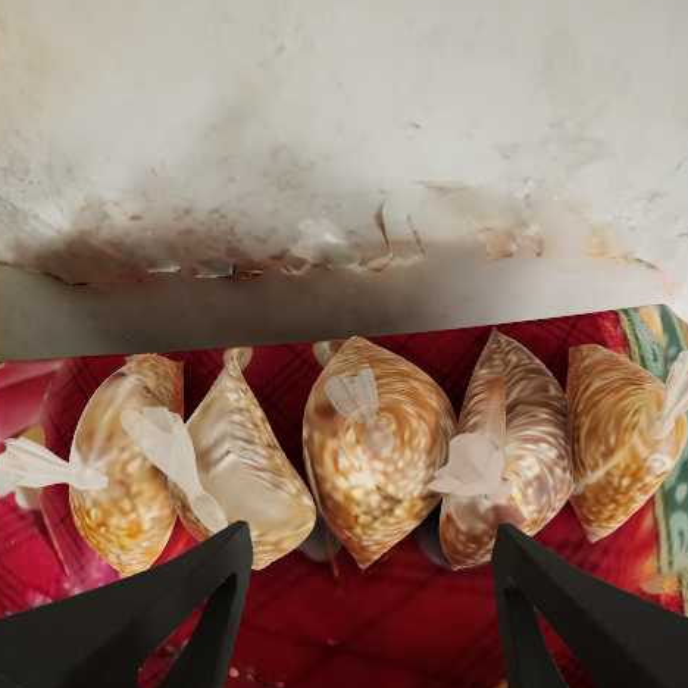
[INFO] pixel 77,579 range from camera: 22.2 cm
[INFO] est. distance pixel 651,334 to pixel 546,566: 26.1 cm
[INFO] pixel 80,66 compared to pixel 546,566, nearer: pixel 546,566
[INFO] extra camera distance pixel 651,334 compared to pixel 360,6: 4.5 cm
[INFO] real distance pixel 80,66 to pixel 457,91: 29.3 cm
[INFO] pixel 457,91 range from camera: 25.0 cm
